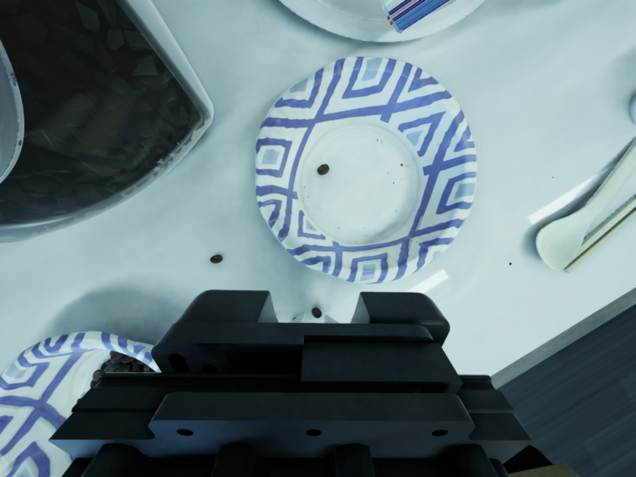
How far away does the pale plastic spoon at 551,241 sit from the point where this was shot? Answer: Roughly 16.7 cm from the viewpoint.
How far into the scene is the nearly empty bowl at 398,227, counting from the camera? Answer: I'd say 15.8 cm.
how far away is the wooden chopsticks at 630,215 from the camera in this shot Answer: About 16.7 cm from the camera.
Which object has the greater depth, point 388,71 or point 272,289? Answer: Point 272,289 sits farther back.
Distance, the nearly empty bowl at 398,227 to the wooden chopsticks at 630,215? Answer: Roughly 20.9 cm in a straight line.
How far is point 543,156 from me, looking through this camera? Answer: I'd estimate 16.5 cm.
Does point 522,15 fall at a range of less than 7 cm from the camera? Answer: No
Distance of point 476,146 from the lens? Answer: Looks like 16.2 cm.
